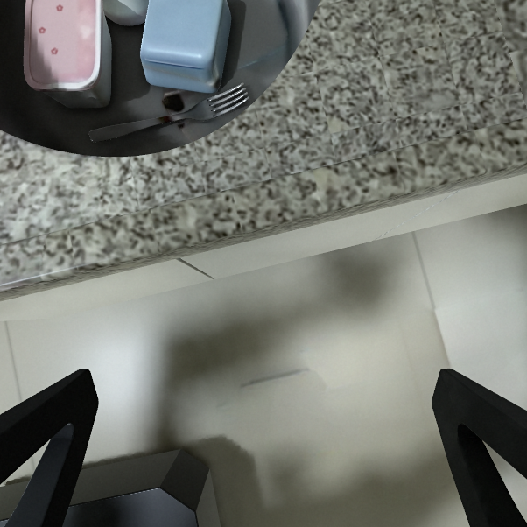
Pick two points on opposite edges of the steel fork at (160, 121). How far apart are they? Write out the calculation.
Actual size: about 16.1 cm
Edge pixels: (96, 141), (246, 95)
Apparent size = sqrt((246 - 96)^2 + (141 - 95)^2) = 157 px
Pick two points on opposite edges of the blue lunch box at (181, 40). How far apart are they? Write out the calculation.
Actual size: about 8.5 cm
Edge pixels: (142, 35), (226, 47)
Apparent size = sqrt((226 - 142)^2 + (47 - 35)^2) = 85 px
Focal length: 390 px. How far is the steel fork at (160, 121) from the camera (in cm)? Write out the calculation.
Depth = focal length * actual size / apparent size = 390 * 16.1 / 157 = 40.0 cm
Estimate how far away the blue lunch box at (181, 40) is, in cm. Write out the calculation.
Depth = focal length * actual size / apparent size = 390 * 8.5 / 85 = 39.0 cm
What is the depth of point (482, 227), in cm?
105.5
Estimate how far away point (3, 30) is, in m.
0.395
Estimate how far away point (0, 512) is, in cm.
82.1
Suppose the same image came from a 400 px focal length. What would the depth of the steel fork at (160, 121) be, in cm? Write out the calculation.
Depth = focal length * actual size / apparent size = 400 * 16.1 / 157 = 41.0 cm
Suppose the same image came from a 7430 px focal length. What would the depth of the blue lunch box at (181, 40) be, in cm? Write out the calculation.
Depth = focal length * actual size / apparent size = 7430 * 8.5 / 85 = 743.0 cm
